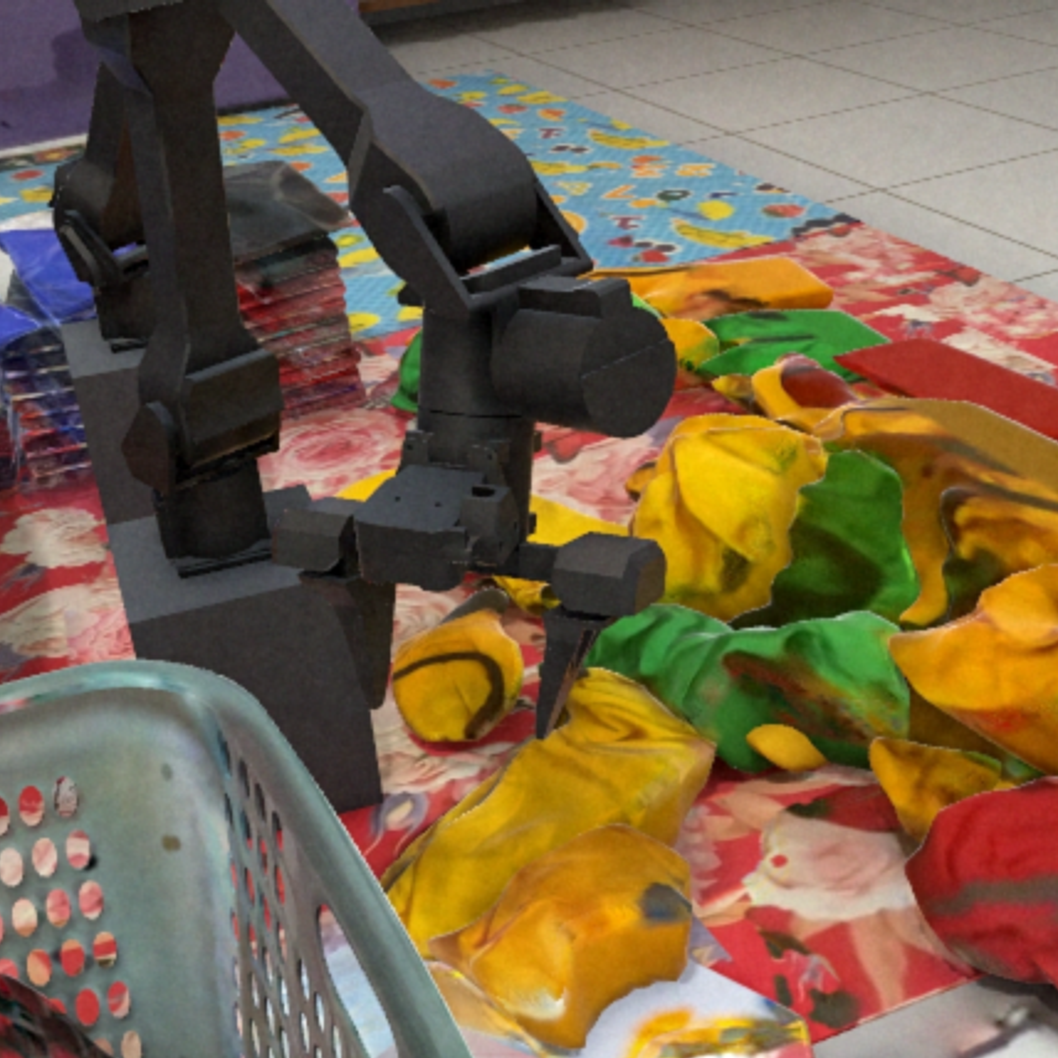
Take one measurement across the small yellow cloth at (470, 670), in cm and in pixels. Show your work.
True span: about 10.2 cm
Opposite edges: (403, 717), (514, 640)
Apparent span = sqrt((514 - 403)^2 + (717 - 640)^2) = 135 px
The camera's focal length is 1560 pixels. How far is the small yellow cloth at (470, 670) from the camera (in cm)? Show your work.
Depth = focal length * true span / apparent span = 1560 * 10.2 / 135 = 117.9 cm
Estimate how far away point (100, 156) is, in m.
1.295
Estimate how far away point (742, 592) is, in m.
1.168
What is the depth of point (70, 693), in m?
0.686
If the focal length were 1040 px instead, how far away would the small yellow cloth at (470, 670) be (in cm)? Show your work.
Depth = focal length * true span / apparent span = 1040 * 10.2 / 135 = 78.6 cm
